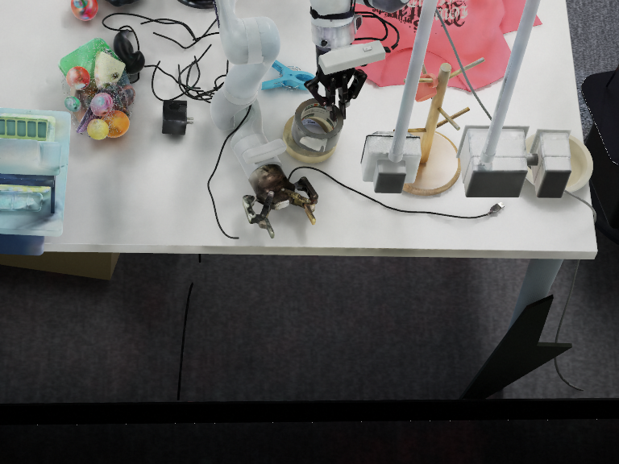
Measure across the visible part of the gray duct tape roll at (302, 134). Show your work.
Physical size ≈ 10.1 cm
Opposite edges: (293, 118), (339, 133)
Size in the image = √((339 - 293)² + (133 - 118)²) = 48 px
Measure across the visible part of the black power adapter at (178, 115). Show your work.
Physical size ≈ 7.3 cm
Opposite edges: (178, 99), (178, 134)
Size in the image = 134 - 99 = 35 px
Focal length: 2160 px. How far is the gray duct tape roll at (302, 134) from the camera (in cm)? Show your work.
Distance = focal length × physical size / size in the image = 2160 × 10.1 / 48 = 454.5 cm
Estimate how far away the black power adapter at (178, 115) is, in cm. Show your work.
Distance = focal length × physical size / size in the image = 2160 × 7.3 / 35 = 450.5 cm
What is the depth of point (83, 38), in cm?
464.4
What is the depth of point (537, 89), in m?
4.696
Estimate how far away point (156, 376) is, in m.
5.068
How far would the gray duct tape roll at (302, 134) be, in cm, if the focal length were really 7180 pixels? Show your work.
Distance = focal length × physical size / size in the image = 7180 × 10.1 / 48 = 1510.8 cm
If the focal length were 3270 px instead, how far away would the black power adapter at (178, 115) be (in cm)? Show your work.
Distance = focal length × physical size / size in the image = 3270 × 7.3 / 35 = 682.0 cm
